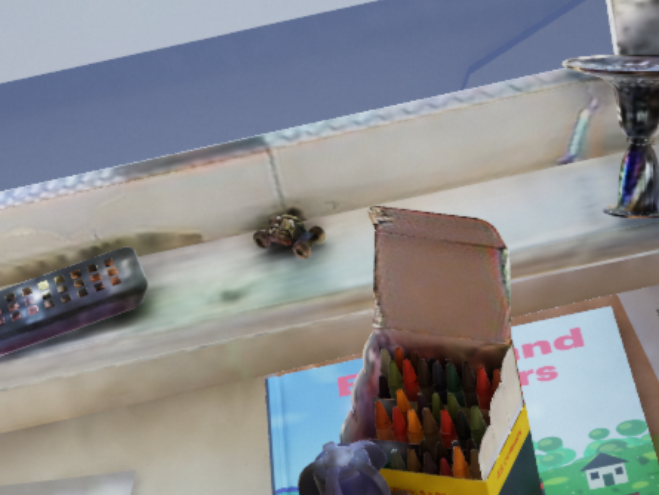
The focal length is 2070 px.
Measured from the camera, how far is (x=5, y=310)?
126.0 centimetres

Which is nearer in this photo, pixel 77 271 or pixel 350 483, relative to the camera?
pixel 350 483

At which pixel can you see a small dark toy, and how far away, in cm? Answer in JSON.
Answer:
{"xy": [307, 239], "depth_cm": 126.6}

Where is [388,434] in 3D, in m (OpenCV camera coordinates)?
(0.029, 0.091, 0.997)

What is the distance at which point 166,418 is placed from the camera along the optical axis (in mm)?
1290

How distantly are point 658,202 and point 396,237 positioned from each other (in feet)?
0.897

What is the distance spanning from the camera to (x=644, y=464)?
1.069 meters

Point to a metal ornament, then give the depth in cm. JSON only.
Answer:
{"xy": [640, 117], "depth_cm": 119.3}

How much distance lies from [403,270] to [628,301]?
24.7 cm

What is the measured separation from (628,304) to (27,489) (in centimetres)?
38.1

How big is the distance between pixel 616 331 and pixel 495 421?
216mm

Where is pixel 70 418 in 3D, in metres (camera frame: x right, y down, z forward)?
(-0.165, 0.109, 1.312)

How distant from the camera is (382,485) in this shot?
0.938 metres

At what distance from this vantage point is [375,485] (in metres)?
0.938

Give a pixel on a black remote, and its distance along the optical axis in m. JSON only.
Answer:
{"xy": [58, 294], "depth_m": 1.262}

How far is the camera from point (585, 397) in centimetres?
112.1

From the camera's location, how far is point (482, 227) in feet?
3.119

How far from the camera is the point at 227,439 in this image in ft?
4.134
